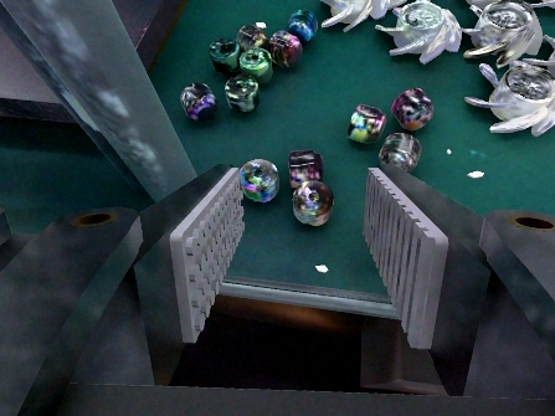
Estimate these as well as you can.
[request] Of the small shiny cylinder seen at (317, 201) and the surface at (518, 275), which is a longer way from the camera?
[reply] It's the small shiny cylinder seen at (317, 201).
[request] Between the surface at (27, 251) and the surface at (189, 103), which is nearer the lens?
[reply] The surface at (27, 251) is nearer.
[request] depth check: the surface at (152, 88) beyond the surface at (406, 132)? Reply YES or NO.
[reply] NO
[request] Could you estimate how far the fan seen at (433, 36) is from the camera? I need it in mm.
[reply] The camera is 213 mm from the fan seen at (433, 36).
